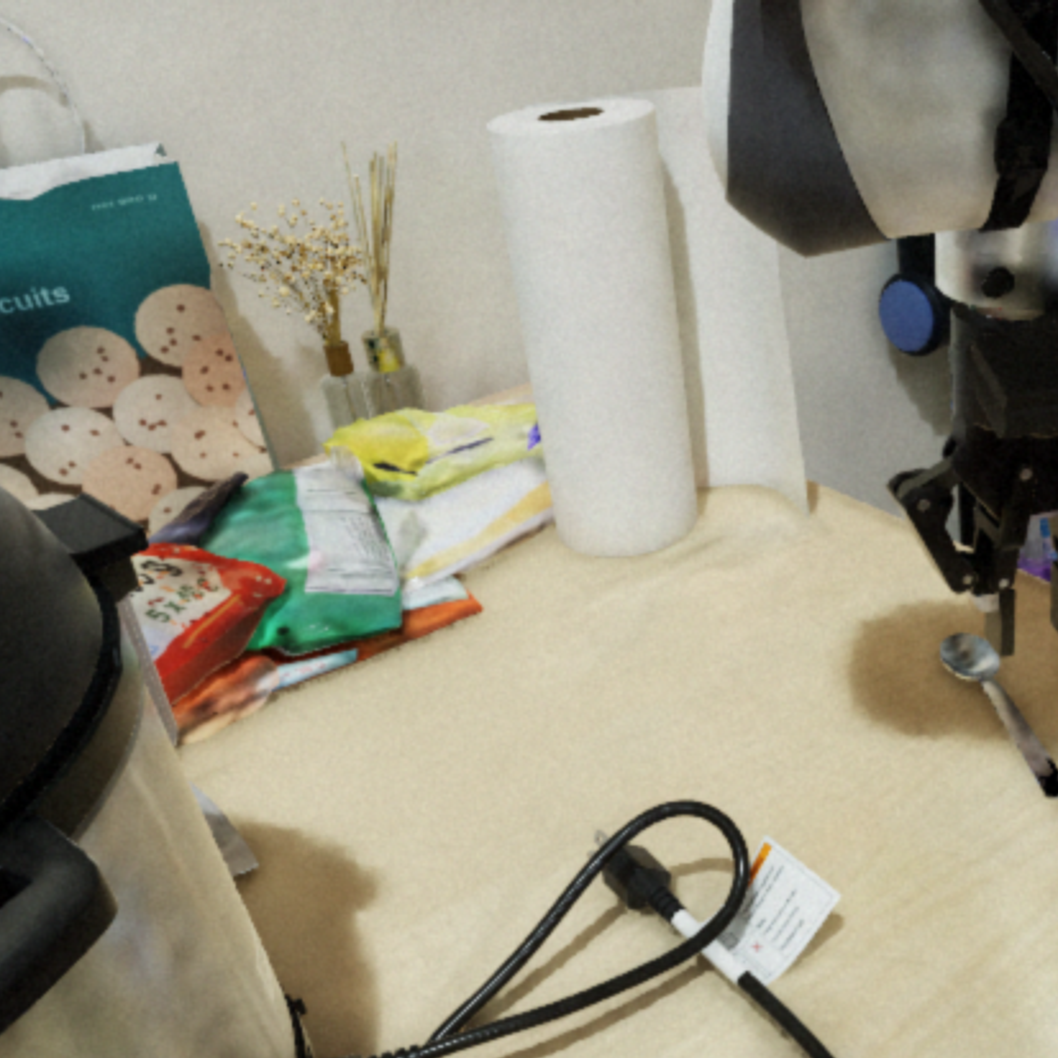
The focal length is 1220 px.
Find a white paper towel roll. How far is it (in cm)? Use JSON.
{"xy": [680, 288], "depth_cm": 85.5}
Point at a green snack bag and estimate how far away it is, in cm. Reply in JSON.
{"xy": [283, 513], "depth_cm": 82.5}
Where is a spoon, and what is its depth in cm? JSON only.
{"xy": [964, 659], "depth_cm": 70.4}
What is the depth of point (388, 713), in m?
0.72
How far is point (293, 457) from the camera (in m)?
1.08
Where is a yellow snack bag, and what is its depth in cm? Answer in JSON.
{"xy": [482, 434], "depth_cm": 91.1}
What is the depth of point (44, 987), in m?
0.27
